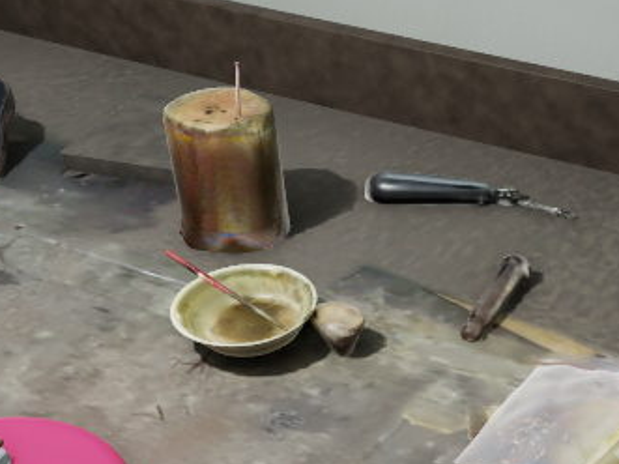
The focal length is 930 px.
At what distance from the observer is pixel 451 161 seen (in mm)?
643

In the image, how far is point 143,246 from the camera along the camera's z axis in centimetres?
57.4

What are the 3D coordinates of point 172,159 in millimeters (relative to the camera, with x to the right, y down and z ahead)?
(-69, -37, 548)

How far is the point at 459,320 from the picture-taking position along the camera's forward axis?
48.8 centimetres

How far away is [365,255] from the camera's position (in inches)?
21.63

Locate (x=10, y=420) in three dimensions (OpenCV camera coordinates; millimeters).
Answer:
(-124, 83, 438)

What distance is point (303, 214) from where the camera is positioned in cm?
59.4

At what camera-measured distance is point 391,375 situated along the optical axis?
45.5 cm

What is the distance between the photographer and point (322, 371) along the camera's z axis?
1.517ft

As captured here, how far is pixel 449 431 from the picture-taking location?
41.7 centimetres
